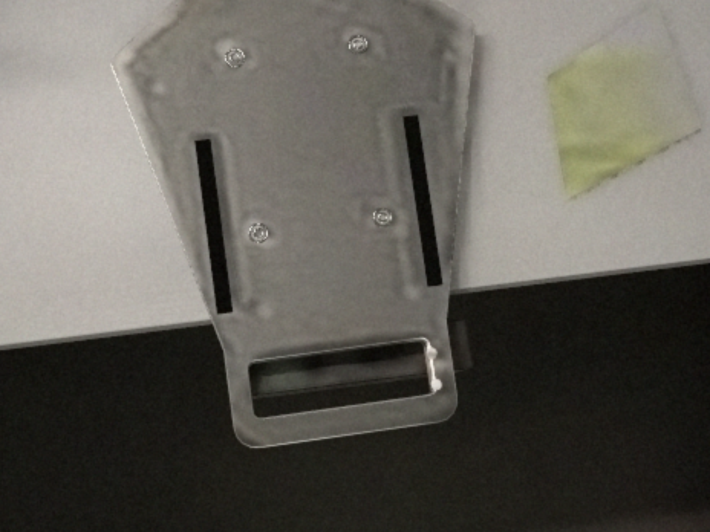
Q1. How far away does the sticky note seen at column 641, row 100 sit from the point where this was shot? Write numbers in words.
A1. Six hundred ninety-three millimetres.

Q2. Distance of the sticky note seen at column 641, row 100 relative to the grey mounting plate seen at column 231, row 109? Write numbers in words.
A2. Two hundred thirty-three millimetres.

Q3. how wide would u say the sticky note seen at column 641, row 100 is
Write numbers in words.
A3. Eighty-three millimetres.

